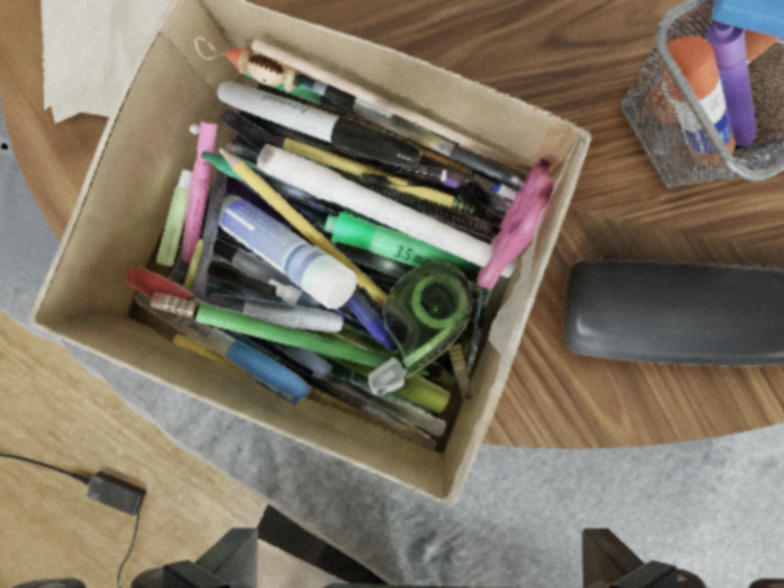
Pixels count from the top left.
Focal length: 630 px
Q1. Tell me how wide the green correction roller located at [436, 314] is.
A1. My estimate is 57 mm.

